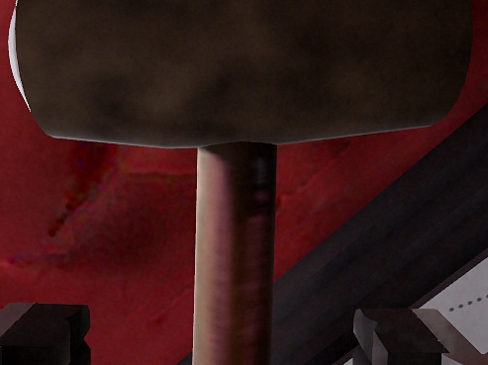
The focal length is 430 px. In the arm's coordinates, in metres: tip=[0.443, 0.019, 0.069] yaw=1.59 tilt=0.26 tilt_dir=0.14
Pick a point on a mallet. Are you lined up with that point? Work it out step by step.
Mallet: at (161, 18)
Going straight down, the gripper lands at: (218, 228)
Gap right in the image ≈ -0.014 m
Gap up in the image ≈ 0.060 m
Image right, in the arm's axes = (cos(yaw), sin(yaw)) = (cos(1.59), sin(1.59)) = (-0.019, 1.000)
Image up, in the arm's axes = (-sin(yaw), cos(yaw)) = (-1.000, -0.019)
Move = gap right × image right + gap up × image up = -0.014 × (-0.019, 1.000) + 0.060 × (-1.000, -0.019) = (-0.060, -0.015) m
New position = tip + move = (0.443, 0.019) + (-0.060, -0.015) = (0.383, 0.004) m
Length of the move = √((-0.060)² + (-0.015)²) = 0.062 m
Lined up (within 0.02 m)? 0.062 ≥ 0.02, so no
